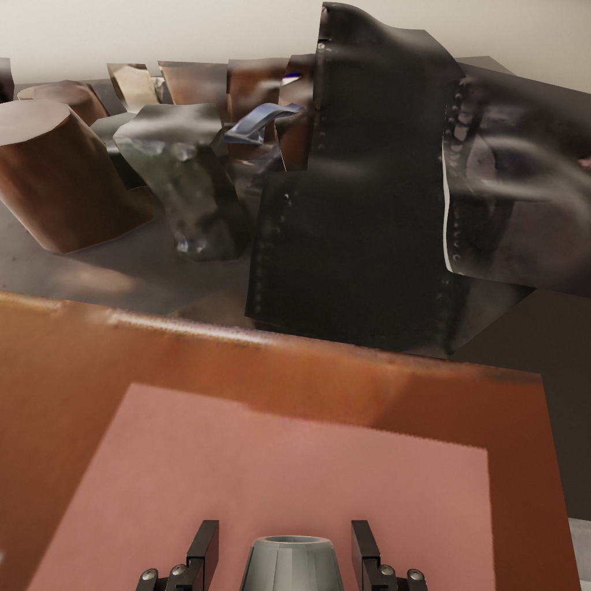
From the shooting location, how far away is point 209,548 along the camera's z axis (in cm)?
12.0

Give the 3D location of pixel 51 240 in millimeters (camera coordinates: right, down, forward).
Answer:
(-1032, -230, 1249)

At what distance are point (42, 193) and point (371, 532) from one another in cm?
143.9

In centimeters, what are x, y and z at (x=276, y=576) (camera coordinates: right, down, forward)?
(-0.7, 10.2, 10.8)

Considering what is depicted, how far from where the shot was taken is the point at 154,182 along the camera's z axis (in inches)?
41.48

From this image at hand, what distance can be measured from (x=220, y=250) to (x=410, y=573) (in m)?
1.247

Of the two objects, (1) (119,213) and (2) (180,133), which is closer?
(2) (180,133)

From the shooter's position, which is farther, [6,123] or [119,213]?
[119,213]

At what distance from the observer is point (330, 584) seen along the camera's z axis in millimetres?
110

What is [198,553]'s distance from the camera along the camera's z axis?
11.6cm

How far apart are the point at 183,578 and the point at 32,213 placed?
1.478 metres

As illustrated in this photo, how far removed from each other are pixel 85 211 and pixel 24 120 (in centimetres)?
33.2

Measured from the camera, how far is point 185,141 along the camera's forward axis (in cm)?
92.9

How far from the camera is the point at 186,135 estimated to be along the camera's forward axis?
3.085ft

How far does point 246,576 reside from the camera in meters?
0.115

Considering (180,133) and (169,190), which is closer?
(180,133)

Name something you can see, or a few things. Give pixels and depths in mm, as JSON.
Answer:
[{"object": "dark gray bag", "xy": [157, 138], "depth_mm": 940}]

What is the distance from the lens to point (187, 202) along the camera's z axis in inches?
44.93
